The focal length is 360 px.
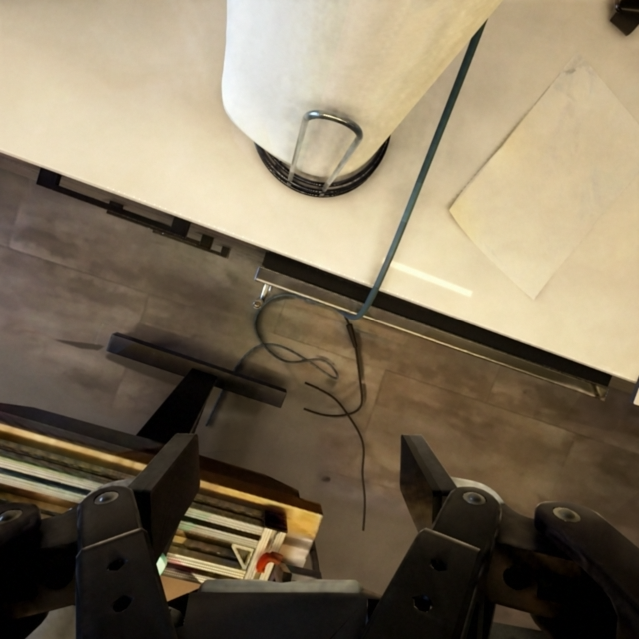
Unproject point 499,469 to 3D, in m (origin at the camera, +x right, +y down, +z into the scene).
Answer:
(0.768, 0.638, 1.524)

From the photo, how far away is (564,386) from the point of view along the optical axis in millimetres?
579

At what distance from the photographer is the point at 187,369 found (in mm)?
1202

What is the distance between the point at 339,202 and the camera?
45.1 cm

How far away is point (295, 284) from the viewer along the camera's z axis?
19.98 inches

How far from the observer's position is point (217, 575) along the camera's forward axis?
55.7 centimetres

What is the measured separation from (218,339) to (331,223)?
0.953 metres

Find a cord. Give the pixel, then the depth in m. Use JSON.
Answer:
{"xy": [476, 37], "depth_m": 0.342}

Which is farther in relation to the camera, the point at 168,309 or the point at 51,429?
the point at 168,309

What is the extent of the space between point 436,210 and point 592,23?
1.039 ft

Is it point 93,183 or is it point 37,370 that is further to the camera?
point 37,370

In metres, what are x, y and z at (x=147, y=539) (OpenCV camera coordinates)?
(-0.033, 0.042, 0.068)

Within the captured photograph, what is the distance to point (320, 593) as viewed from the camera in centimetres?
6.4

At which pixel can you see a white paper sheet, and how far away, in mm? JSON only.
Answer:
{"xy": [580, 141], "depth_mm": 483}

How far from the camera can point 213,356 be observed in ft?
4.293

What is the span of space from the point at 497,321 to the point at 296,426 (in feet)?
3.381

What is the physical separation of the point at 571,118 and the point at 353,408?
113.1 centimetres

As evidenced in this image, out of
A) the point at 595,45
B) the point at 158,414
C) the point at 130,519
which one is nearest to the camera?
the point at 130,519

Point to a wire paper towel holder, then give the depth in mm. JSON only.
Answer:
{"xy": [309, 191], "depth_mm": 425}

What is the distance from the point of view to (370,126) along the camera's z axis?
10.84 inches
